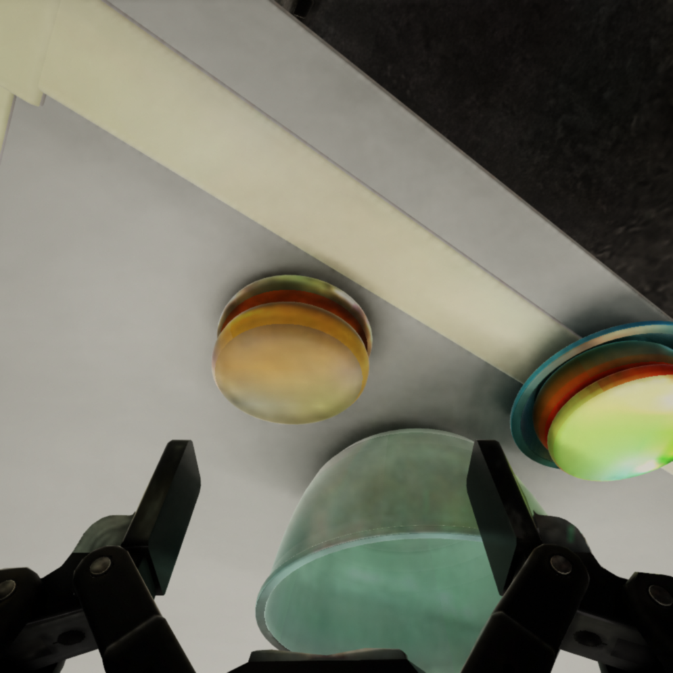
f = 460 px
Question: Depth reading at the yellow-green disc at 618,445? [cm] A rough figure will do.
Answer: 21

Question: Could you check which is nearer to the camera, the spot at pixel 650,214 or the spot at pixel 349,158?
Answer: spot at pixel 349,158

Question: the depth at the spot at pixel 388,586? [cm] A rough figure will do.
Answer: 30

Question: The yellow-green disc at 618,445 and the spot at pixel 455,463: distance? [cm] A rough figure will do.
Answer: 8

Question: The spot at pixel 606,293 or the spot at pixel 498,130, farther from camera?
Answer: spot at pixel 498,130

